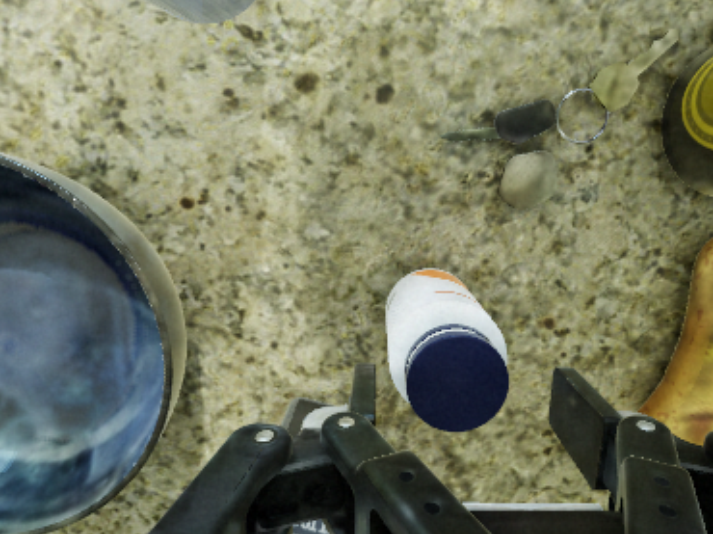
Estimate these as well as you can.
Estimate how far the white bottle at (434, 309) sits to the left or right of the gripper tips. [mm]
-> 6 mm left
Where does the white bottle at (434, 309) lie vertically with respect to the gripper's line of approach, according to the wrist camera (mm)?
-> 18 mm up
Point (355, 27) is on the left or the right of the end effector?
[A] left
[B] right
-> [A]
Determine whether point (27, 469) is within 400 mm of the end-effector fingertips.
[A] No
[B] Yes
-> [B]
